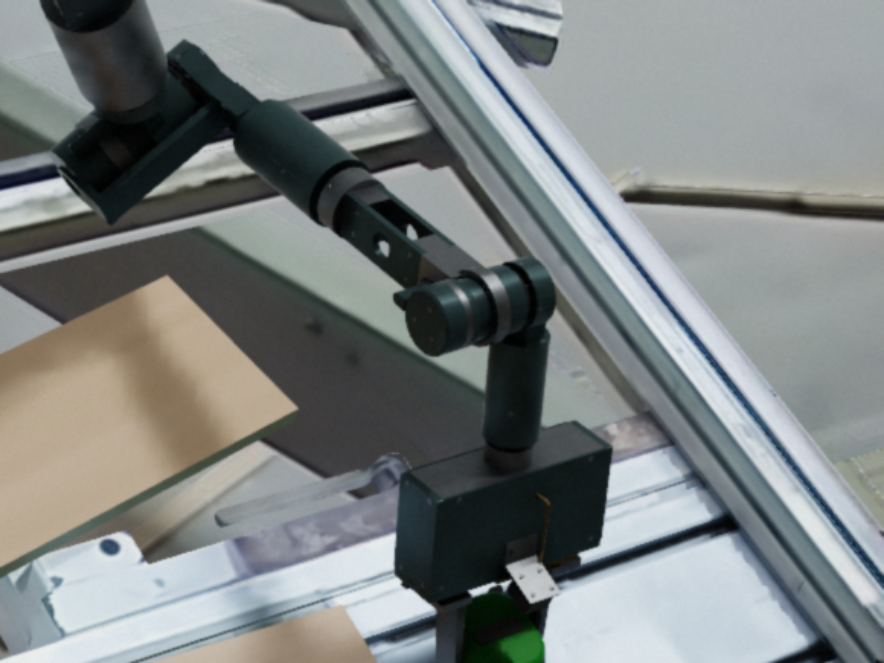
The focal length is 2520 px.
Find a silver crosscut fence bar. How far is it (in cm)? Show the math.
Pixel: (768, 465)
Edges: (612, 359), (697, 295)
Size in pixels = sqrt((697 - 612)^2 + (359 - 295)^2) = 106 px
Real size: about 8.7 cm
Depth = focal length * real size / size in pixels = 2520 * 8.7 / 106 = 206.8 cm
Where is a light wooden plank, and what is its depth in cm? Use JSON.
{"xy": [191, 398], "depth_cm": 190.5}
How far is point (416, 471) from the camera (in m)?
1.716
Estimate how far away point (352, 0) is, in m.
2.277
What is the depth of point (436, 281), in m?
1.657
